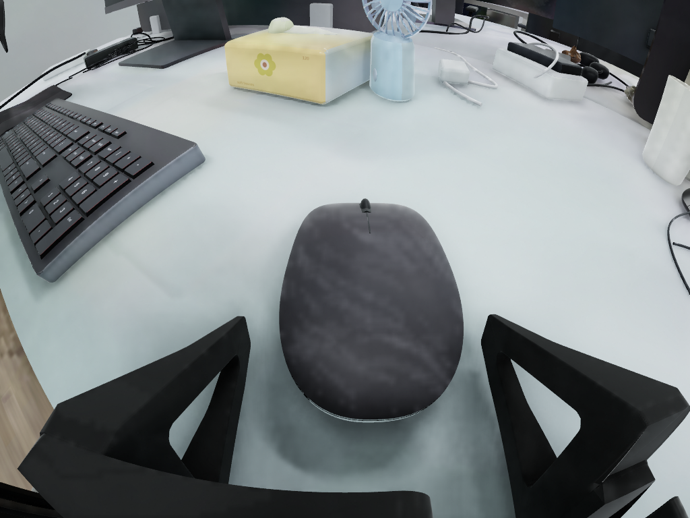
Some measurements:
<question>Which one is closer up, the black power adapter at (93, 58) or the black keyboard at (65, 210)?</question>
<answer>The black keyboard is nearer.</answer>
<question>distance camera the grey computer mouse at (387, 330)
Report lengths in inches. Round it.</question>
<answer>Roughly 4 inches.</answer>
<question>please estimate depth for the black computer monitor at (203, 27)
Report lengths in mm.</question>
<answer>The camera is 486 millimeters from the black computer monitor at (203, 27).</answer>
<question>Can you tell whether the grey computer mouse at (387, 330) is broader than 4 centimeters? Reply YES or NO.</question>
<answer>YES.</answer>
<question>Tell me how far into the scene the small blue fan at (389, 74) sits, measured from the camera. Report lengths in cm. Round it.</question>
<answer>27 centimeters, roughly.</answer>
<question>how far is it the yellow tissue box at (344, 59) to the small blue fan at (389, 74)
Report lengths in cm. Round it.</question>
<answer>Roughly 4 centimeters in a straight line.</answer>
